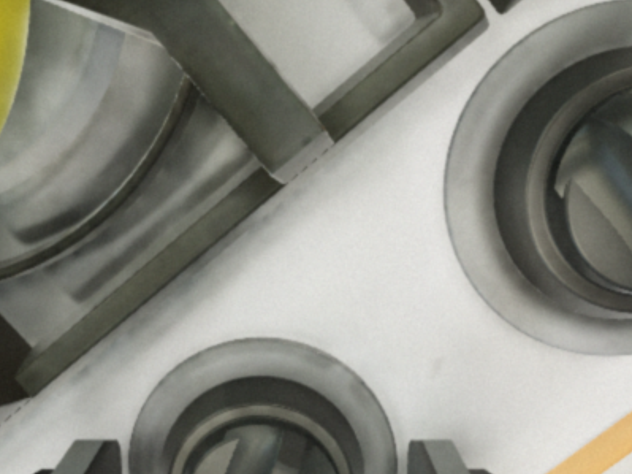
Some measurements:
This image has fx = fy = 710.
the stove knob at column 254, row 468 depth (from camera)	4 in
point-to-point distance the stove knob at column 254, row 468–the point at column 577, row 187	3 in
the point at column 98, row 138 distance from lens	5 in
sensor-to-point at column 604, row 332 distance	5 in
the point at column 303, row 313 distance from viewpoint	5 in
